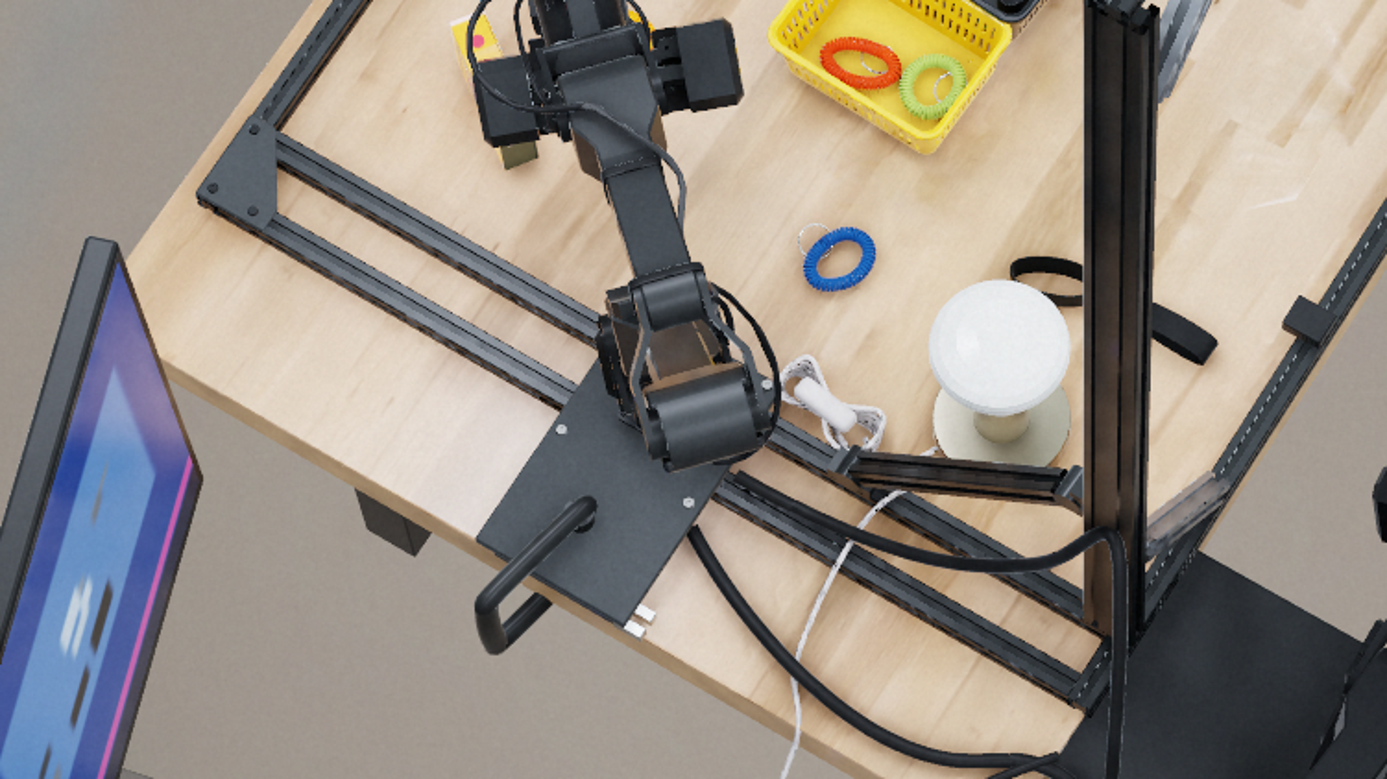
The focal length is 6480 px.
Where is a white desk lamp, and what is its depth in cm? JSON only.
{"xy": [1016, 370], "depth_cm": 451.3}
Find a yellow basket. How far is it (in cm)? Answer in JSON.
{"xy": [885, 107], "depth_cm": 476.9}
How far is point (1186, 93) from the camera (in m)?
4.771
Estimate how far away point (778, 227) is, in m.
4.740
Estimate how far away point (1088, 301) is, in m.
4.036
